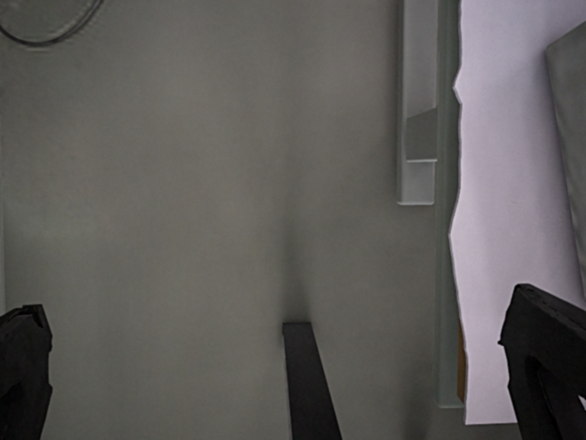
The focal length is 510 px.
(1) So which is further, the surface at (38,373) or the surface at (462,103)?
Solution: the surface at (462,103)
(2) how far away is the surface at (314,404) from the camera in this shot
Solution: 65.4 centimetres
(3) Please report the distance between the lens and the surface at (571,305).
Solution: 8.9 centimetres
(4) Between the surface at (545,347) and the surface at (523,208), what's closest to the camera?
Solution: the surface at (545,347)
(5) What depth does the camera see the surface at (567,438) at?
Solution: 8.7 centimetres
